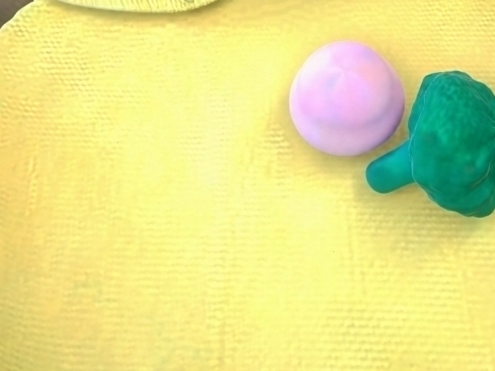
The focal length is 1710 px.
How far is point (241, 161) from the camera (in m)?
0.65
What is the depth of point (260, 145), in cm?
65.5
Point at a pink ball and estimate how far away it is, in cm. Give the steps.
Pixel: (347, 120)
Edge pixels: (303, 64), (389, 137)
Size in the image = sqrt((389 - 303)^2 + (137 - 64)^2) = 113 px
True size: about 4.2 cm
Distance = focal length * true size / size in the image = 1710 * 4.2 / 113 = 63.6 cm
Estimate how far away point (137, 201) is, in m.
0.65
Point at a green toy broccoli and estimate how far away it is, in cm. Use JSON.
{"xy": [452, 152], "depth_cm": 59.9}
